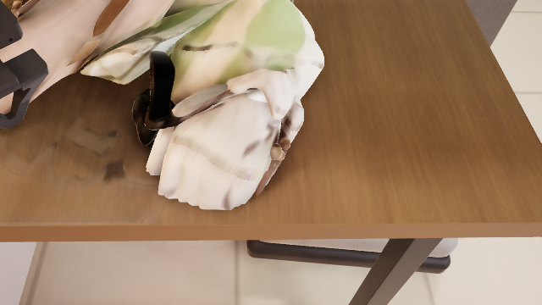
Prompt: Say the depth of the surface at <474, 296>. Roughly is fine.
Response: ~43 inches.

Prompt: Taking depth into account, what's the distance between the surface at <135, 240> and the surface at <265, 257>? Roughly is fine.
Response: ~29 inches.

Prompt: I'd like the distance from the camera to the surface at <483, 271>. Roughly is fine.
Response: ~44 inches.

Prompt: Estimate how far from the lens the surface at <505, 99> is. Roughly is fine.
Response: ~17 inches.

